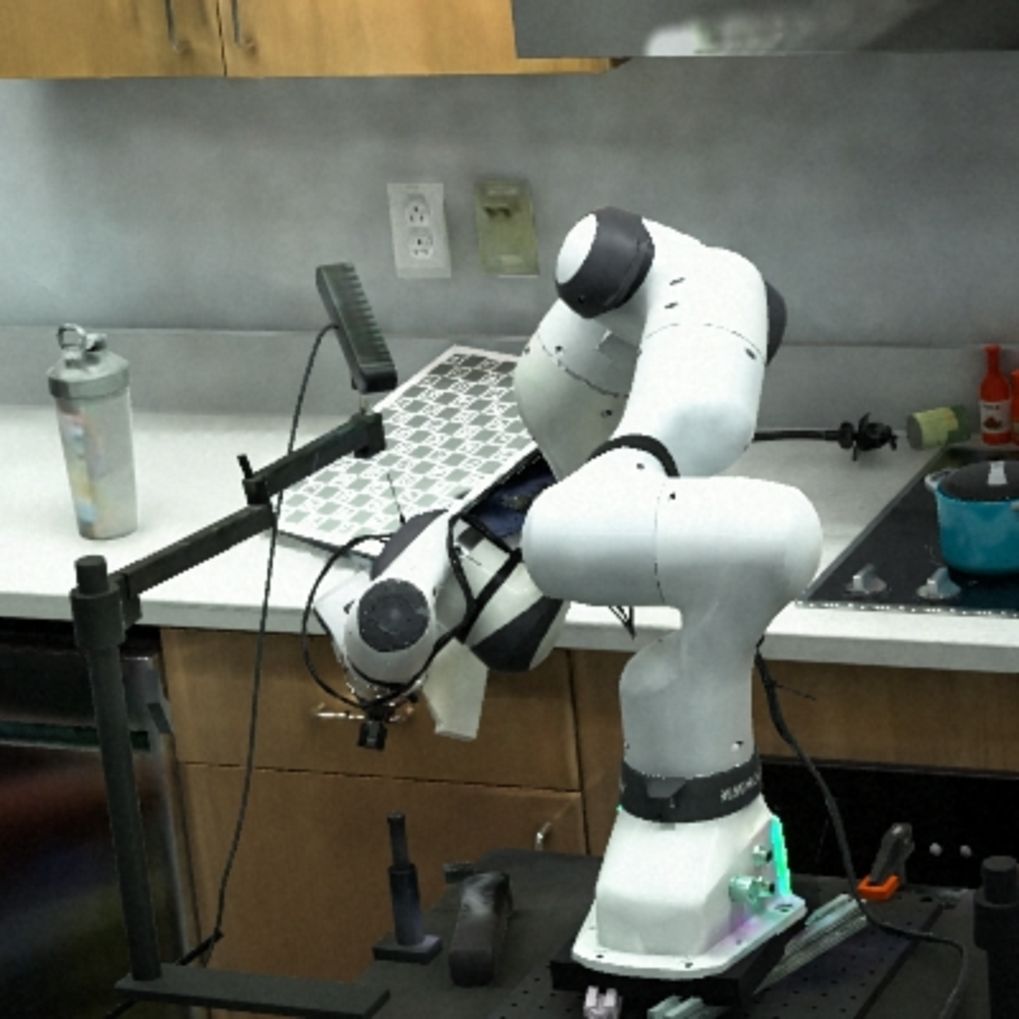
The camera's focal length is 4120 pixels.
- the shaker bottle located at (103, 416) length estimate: 0.8 ft
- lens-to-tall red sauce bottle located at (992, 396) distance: 14.6 ft
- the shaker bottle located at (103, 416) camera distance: 14.7 ft
